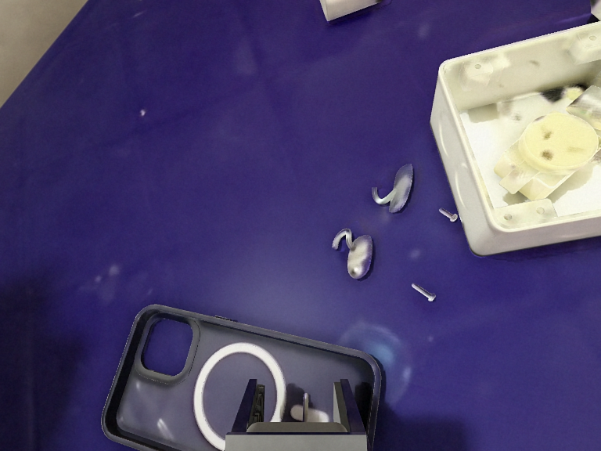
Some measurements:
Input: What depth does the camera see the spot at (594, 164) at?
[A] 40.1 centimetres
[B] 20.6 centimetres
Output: [B]
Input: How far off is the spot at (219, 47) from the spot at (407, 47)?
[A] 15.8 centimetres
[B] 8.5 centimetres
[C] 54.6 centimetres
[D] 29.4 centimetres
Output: [A]
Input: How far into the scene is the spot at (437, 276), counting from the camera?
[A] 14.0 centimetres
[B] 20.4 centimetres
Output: [B]
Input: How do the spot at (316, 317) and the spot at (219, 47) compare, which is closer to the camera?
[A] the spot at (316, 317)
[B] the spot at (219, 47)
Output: [A]
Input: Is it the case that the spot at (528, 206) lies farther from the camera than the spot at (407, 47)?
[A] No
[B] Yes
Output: [A]
